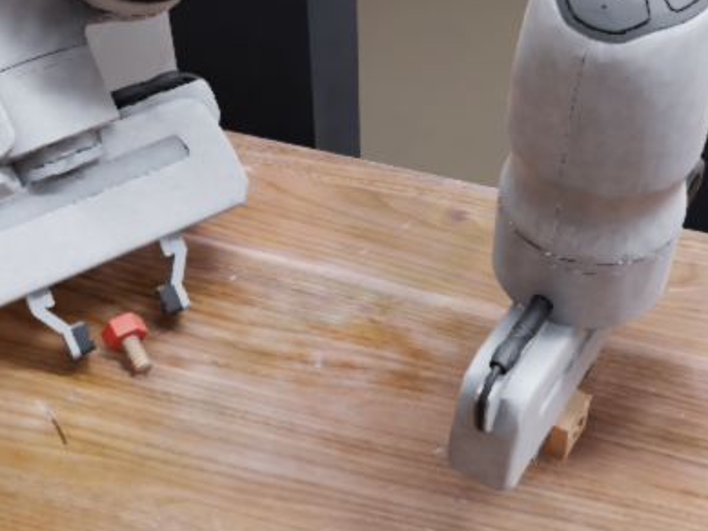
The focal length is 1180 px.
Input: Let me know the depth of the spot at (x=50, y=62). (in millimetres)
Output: 663
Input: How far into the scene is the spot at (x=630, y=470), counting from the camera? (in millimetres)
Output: 667
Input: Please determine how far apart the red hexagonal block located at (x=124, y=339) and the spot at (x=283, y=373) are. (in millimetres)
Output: 98
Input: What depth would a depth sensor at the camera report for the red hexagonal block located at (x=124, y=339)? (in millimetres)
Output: 720
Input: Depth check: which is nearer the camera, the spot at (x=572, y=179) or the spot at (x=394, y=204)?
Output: spot at (x=572, y=179)
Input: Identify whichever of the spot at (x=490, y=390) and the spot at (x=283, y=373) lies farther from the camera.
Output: spot at (x=283, y=373)
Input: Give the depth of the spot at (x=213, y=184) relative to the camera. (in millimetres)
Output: 723
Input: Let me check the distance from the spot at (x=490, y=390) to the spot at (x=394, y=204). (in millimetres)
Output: 306
